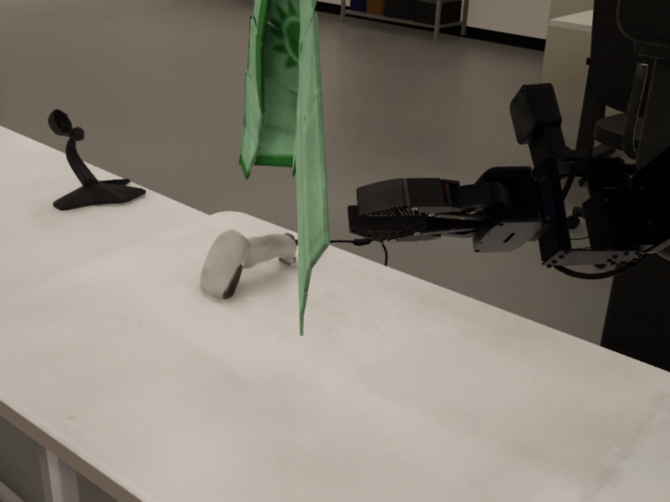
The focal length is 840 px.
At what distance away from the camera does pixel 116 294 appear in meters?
1.233

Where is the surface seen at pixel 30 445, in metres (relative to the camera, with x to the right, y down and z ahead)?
(-0.753, 0.483, 2.091)

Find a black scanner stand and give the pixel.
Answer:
(86,197)

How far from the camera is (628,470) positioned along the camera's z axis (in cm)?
91.2

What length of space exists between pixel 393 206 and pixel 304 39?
0.236 m

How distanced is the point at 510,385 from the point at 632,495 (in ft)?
0.708

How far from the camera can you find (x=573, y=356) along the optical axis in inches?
44.03

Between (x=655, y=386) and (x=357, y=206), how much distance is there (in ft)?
1.707

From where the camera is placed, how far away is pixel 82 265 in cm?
131.4

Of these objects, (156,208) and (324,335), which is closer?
(324,335)

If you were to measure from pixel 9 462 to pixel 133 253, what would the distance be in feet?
3.147

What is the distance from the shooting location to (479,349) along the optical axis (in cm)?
112.8

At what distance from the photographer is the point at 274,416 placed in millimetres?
979

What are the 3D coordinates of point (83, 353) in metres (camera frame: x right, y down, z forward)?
(-0.324, 0.132, 1.086)

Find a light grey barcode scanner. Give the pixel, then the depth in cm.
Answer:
(219,262), 122.6 cm

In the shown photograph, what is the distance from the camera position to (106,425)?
952 millimetres

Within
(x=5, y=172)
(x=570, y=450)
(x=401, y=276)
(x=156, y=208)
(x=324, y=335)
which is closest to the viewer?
(x=570, y=450)

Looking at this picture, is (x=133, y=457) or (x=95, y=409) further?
(x=95, y=409)

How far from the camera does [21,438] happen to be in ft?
6.938
